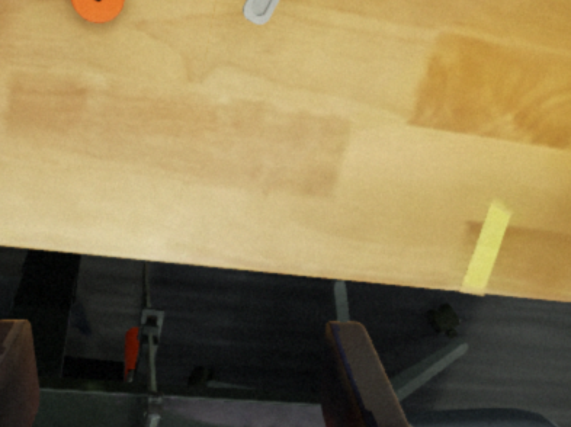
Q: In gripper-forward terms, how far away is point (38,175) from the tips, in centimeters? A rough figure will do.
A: Something like 31 cm.
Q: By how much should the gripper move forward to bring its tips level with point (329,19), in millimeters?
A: 341 mm along the approach axis.
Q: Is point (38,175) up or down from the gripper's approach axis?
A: It's down in the gripper's frame.
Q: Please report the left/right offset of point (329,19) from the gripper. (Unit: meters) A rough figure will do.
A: Maybe 0.10 m right.
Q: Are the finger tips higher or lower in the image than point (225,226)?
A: The finger tips are lower in the image.
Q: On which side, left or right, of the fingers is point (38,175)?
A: Easy: left.
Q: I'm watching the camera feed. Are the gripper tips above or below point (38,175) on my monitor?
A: In the frame, the gripper tips are below point (38,175).
